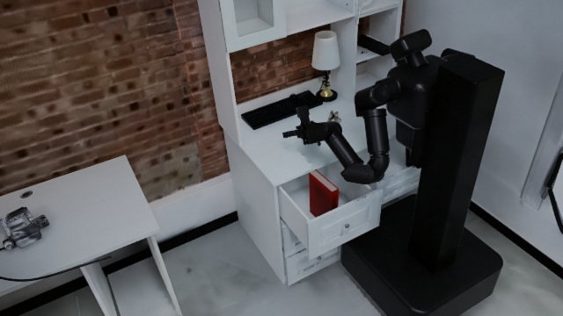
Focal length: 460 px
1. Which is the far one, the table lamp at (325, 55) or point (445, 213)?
table lamp at (325, 55)
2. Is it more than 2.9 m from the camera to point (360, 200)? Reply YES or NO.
NO.
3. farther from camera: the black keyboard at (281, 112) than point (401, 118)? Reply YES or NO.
YES.
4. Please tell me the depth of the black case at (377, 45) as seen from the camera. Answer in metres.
2.50
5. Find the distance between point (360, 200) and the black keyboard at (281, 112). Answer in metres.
0.75
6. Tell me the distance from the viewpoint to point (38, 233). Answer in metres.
1.90
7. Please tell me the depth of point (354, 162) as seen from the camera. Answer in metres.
1.79
